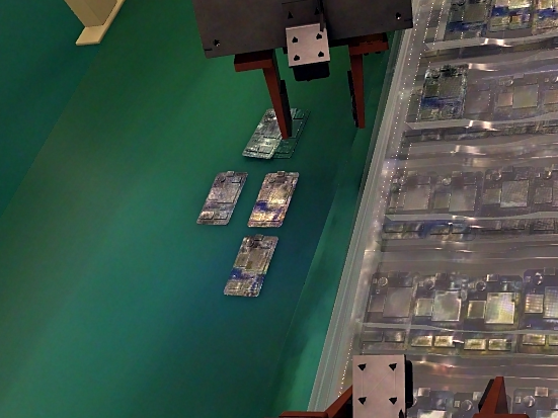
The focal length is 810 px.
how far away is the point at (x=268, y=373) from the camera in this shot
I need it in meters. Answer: 0.631 m.
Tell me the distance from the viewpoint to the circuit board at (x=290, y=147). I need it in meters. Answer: 0.767 m.
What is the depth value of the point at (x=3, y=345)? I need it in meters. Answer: 0.775 m.
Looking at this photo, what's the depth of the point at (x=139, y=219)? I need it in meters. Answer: 0.801 m.
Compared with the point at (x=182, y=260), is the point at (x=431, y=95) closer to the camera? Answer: Yep.
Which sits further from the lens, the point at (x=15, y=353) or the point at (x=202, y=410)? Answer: The point at (x=15, y=353).
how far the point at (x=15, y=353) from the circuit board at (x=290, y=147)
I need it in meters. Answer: 0.318 m.
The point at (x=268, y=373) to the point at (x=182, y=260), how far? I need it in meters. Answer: 0.159 m.
